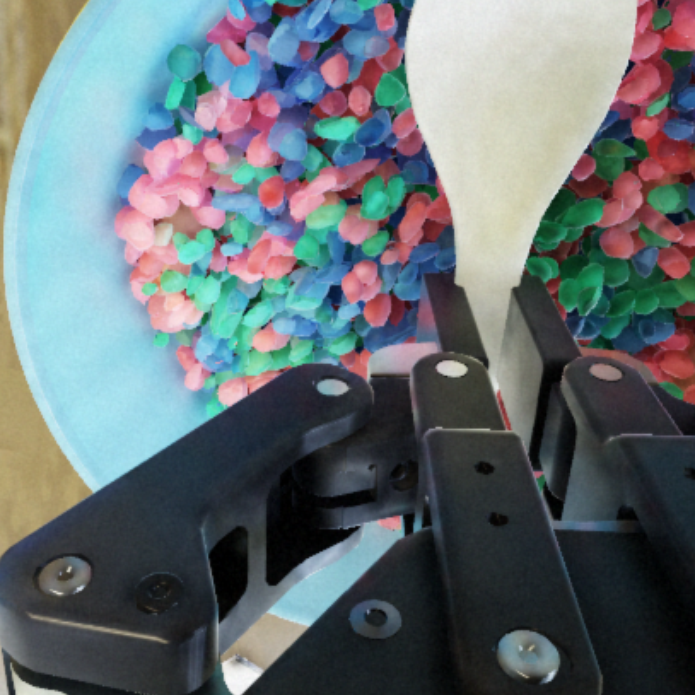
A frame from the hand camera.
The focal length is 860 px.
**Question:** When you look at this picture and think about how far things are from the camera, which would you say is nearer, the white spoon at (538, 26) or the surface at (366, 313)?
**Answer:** The white spoon at (538, 26).

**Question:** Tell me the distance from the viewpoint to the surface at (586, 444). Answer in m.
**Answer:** 0.12 m.

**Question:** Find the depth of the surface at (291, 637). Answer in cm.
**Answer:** 32 cm.

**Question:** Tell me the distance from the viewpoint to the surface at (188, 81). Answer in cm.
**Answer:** 16 cm.

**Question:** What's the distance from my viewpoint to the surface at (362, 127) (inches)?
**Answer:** 6 in.

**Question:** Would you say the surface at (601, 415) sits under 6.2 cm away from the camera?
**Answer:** No.

